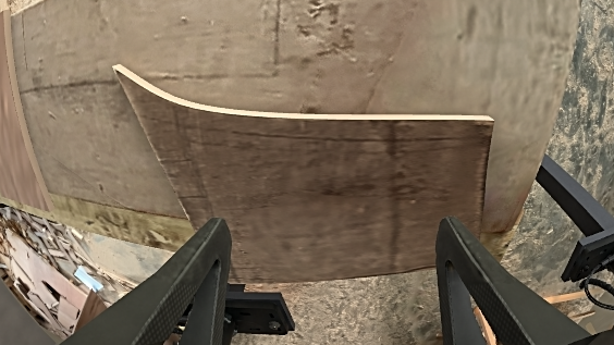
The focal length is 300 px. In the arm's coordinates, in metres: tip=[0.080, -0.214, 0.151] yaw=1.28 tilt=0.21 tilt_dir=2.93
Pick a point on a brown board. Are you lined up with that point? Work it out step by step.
Brown board: at (236, 173)
Spot straight below the gripper: (335, 141)
Error right in the image ≈ -0.062 m
Error up in the image ≈ -0.023 m
Image right, in the arm's axes = (cos(yaw), sin(yaw)) = (cos(1.28), sin(1.28)) = (0.287, 0.958)
Image up, in the arm's axes = (-sin(yaw), cos(yaw)) = (-0.958, 0.287)
Move = error right × image right + error up × image up = -0.062 × (0.287, 0.958) + (-0.023) × (-0.958, 0.287) = (0.004, -0.066) m
New position = tip + move = (0.080, -0.214) + (0.004, -0.066) = (0.084, -0.280) m
Length of the move = √(0.004² + (-0.066)²) = 0.066 m
Lined up (within 0.02 m)? 0.066 ≥ 0.02, so no
